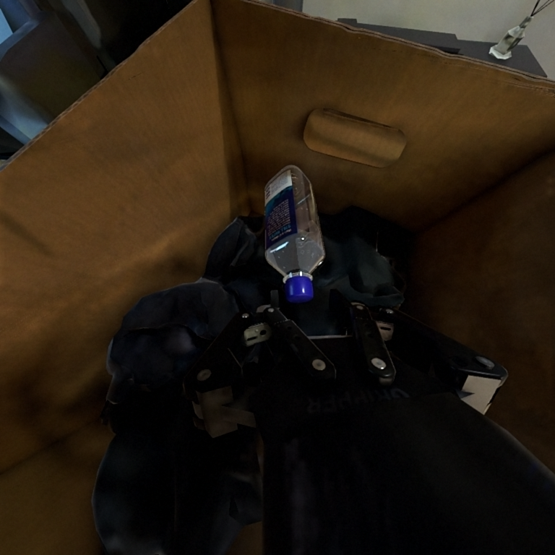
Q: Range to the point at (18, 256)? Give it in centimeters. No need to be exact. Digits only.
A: 9
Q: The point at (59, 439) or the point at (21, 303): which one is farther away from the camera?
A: point at (59, 439)
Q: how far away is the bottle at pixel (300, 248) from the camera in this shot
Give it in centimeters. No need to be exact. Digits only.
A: 17
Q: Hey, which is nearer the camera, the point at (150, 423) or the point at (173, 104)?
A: point at (173, 104)
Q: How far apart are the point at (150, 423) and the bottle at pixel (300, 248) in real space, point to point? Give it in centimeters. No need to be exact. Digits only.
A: 22
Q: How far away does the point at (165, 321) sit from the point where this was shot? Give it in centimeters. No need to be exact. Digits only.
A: 19
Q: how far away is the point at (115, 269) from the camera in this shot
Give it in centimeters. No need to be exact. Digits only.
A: 14
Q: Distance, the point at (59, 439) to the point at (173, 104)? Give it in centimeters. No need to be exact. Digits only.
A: 31
